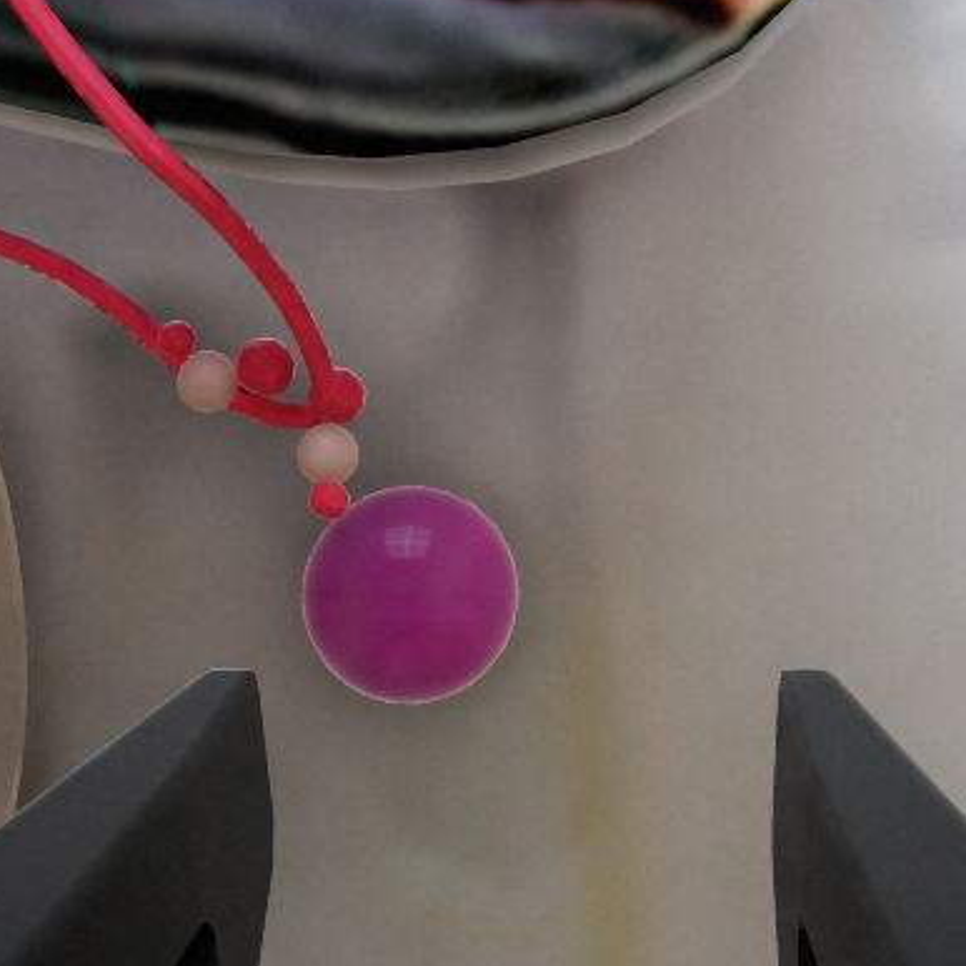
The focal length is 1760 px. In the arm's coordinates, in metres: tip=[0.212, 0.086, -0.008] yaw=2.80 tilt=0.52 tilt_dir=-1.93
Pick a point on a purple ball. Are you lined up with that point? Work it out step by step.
Purple ball: at (394, 624)
Spot straight below the gripper: (556, 616)
Gap right in the image ≈ -0.014 m
Gap up in the image ≈ 0.003 m
Image right, in the arm's axes = (cos(yaw), sin(yaw)) = (cos(2.80), sin(2.80)) = (-0.942, 0.335)
Image up, in the arm's axes = (-sin(yaw), cos(yaw)) = (-0.335, -0.942)
Move = gap right * image right + gap up * image up = -0.014 * (-0.942, 0.335) + 0.003 * (-0.335, -0.942) = (0.012, -0.008) m
Target = tip + move = (0.212, 0.086) + (0.012, -0.008) = (0.224, 0.078) m
Distance to move = sqrt(0.012^2 + (-0.008)^2) = 0.014 m
Lined up (within 0.02 m)? 0.014 < 0.02, so yes
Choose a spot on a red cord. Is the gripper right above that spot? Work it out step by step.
Red cord: at (329, 456)
Spot straight below the gripper: (556, 616)
Gap right in the image ≈ -0.017 m
Gap up in the image ≈ 0.017 m
Image right, in the arm's axes = (cos(yaw), sin(yaw)) = (cos(2.80), sin(2.80)) = (-0.942, 0.335)
Image up, in the arm's axes = (-sin(yaw), cos(yaw)) = (-0.335, -0.942)
Move = gap right * image right + gap up * image up = -0.017 * (-0.942, 0.335) + 0.017 * (-0.335, -0.942) = (0.010, -0.022) m
Target = tip + move = (0.212, 0.086) + (0.010, -0.022) = (0.222, 0.064) m
Distance to move = sqrt(0.010^2 + (-0.022)^2) = 0.024 m
Lined up (within 0.02 m)? 0.024 >= 0.02, so no
